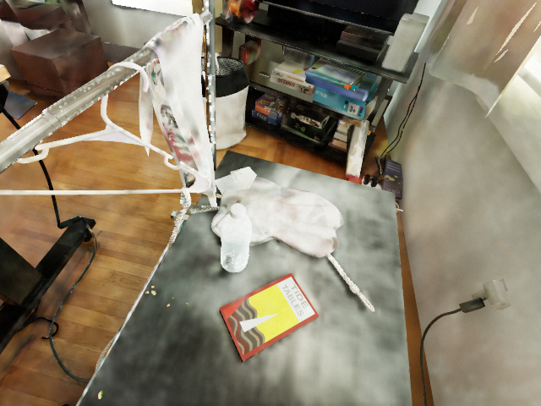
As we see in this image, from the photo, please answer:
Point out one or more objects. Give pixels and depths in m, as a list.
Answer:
- yellow book (272,320): 0.546 m
- water bottle (237,234): 0.501 m
- white cloth (279,209): 0.706 m
- clothes rack (15,145): 0.225 m
- white rope (195,211): 0.704 m
- white coat hanger (118,134): 0.395 m

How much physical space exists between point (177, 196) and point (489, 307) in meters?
1.241

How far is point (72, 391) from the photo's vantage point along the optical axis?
0.775 m

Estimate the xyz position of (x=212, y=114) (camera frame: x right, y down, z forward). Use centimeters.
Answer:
(-15.3, -22.9, 68.7)

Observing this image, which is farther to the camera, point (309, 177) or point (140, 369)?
point (309, 177)

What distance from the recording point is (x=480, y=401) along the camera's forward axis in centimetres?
75.6

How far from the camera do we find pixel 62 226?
0.844m

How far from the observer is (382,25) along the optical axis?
49.74 inches

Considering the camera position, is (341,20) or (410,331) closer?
(410,331)

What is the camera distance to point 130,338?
49.9 cm

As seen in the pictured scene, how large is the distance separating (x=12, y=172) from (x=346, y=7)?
1.827 meters

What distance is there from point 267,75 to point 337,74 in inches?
18.91

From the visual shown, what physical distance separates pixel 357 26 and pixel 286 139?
26.48 inches

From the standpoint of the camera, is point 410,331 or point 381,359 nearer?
point 381,359

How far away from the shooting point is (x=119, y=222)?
117.3 cm

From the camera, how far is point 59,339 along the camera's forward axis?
33.56 inches

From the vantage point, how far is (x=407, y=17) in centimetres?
115.4

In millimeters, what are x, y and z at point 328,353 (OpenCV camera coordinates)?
(112, 296, 540)
